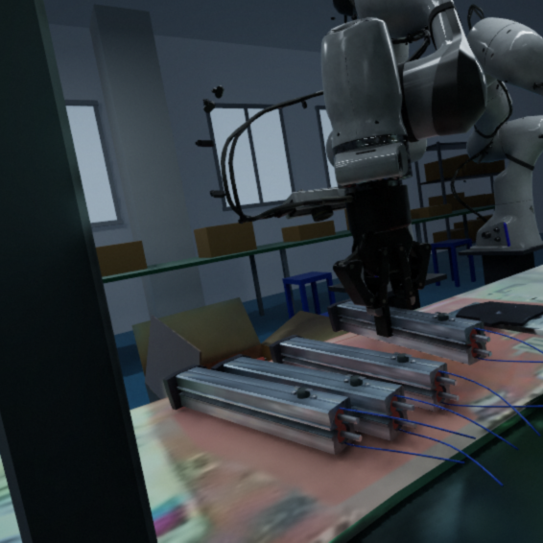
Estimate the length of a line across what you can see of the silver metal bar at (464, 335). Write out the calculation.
Real span: about 4.3 cm
Edges: (458, 361), (468, 319)
Span in pixels = sqrt((468 - 458)^2 + (361 - 319)^2) = 43 px
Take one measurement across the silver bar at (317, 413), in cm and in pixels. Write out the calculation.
Real span: about 4.5 cm
Edges: (308, 446), (324, 392)
Span in pixels = sqrt((324 - 308)^2 + (446 - 392)^2) = 56 px
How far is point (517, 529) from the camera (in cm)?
24.2
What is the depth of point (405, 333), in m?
0.49
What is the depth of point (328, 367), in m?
0.48
